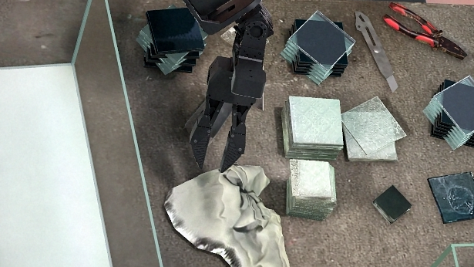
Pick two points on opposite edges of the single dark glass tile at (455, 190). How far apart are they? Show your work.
Real size ≈ 9.2 cm
Edges: (449, 174), (466, 220)
Apparent size = √((466 - 449)² + (220 - 174)²) = 49 px
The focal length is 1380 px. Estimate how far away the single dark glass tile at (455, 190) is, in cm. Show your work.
Depth = focal length × real size / apparent size = 1380 × 9.2 / 49 = 259.1 cm
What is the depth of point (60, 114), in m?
2.339
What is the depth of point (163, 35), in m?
2.399
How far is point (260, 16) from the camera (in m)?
2.127
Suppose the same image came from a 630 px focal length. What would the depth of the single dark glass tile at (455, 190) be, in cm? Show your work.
Depth = focal length × real size / apparent size = 630 × 9.2 / 49 = 118.3 cm
